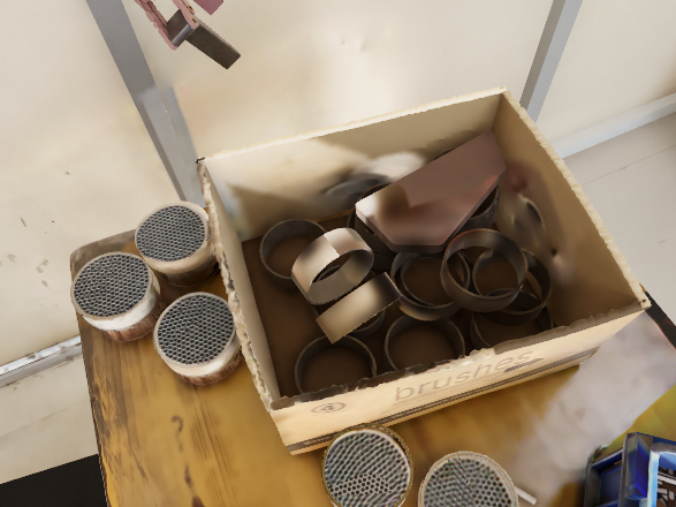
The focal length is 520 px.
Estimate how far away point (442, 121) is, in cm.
56.5
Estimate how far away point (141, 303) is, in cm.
54.6
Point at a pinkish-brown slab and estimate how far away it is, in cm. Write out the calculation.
Pixel: (448, 198)
Edges: (379, 237), (505, 168)
Apparent size = √((505 - 379)² + (237 - 168)²) = 144 px
Actual size ≈ 15.7 cm
Distance from the camera = focal length · actual size / apparent size = 520 · 15.7 / 144 = 56.7 cm
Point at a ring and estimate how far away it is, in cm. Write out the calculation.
Pixel: (385, 292)
Edges: (323, 330), (393, 283)
Apparent size = √((393 - 323)² + (330 - 283)²) = 84 px
Actual size ≈ 8.0 cm
Distance from the camera = focal length · actual size / apparent size = 520 · 8.0 / 84 = 49.5 cm
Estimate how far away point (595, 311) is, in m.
0.506
